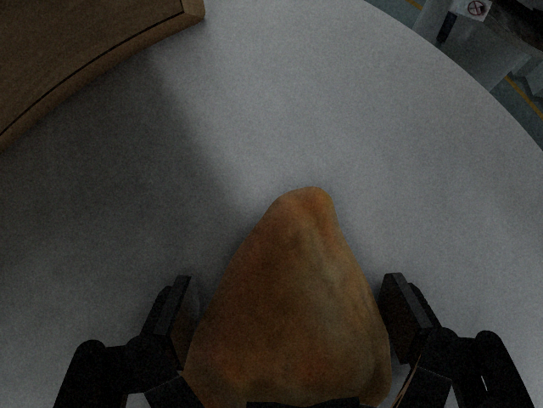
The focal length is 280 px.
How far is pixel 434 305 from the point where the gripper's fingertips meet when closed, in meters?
0.084

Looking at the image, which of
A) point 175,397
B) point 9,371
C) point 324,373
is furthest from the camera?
point 9,371

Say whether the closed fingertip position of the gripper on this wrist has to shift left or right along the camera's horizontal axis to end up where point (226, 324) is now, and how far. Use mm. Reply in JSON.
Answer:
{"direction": "left", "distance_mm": 26}

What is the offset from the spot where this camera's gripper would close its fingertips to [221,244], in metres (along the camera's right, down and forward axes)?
(-0.034, -0.017, 0.013)

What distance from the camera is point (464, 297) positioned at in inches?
5.20

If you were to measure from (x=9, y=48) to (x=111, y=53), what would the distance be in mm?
75

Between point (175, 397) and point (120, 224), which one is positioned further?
point (120, 224)

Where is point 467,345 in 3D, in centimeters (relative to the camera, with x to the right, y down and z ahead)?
(7.1, 5.1, 7.6)

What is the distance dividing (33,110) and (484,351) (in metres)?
0.289

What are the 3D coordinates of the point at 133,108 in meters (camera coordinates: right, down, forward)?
(-0.089, -0.061, 0.160)

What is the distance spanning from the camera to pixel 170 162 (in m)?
0.150

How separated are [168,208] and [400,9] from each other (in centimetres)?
164.5

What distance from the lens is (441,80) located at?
0.166 metres

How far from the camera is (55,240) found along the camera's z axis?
0.140 m

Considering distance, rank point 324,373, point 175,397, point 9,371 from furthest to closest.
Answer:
point 9,371 > point 324,373 > point 175,397

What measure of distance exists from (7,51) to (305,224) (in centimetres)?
20.2

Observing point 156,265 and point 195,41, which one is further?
point 195,41

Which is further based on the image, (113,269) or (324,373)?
(113,269)

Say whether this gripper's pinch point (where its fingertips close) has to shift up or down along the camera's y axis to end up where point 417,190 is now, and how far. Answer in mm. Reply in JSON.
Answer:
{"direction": "up", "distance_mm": 45}

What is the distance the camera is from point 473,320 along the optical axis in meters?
0.129

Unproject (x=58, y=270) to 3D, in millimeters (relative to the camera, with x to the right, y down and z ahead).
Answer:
(-131, 41, 135)

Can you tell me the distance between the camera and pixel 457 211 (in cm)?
14.4

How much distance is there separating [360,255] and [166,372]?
0.106m

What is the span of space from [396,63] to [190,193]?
0.534ft

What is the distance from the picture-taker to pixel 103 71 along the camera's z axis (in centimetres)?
16.6

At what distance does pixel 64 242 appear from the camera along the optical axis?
139mm

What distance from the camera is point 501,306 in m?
0.130
